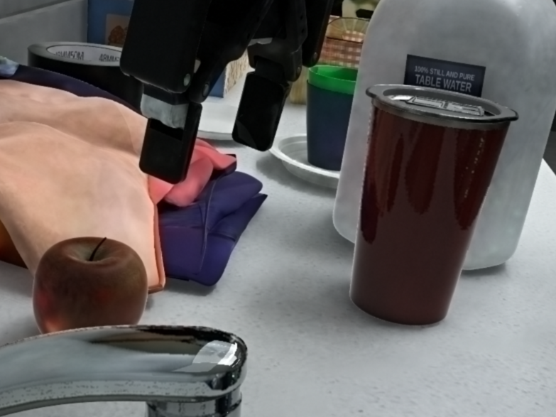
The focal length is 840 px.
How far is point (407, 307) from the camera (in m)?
0.551
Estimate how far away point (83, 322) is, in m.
0.458
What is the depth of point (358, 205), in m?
0.659
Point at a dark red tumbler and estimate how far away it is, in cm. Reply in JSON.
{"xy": [447, 163], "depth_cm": 50.4}
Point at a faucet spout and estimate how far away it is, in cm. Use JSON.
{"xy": [154, 365], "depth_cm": 18.3}
